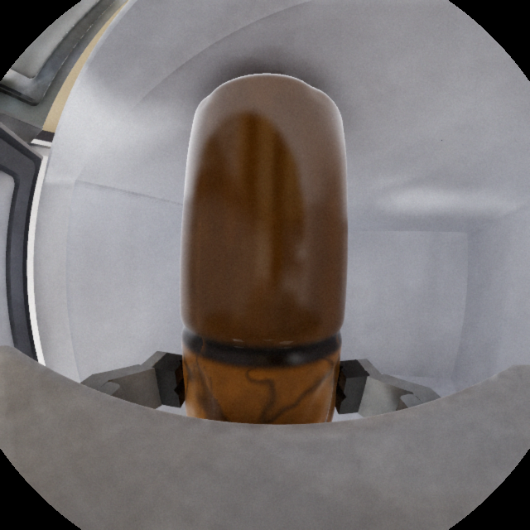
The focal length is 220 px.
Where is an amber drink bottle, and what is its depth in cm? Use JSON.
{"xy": [263, 180], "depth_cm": 5.1}
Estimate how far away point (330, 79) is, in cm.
6.3
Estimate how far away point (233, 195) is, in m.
0.052
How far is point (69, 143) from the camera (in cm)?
8.7
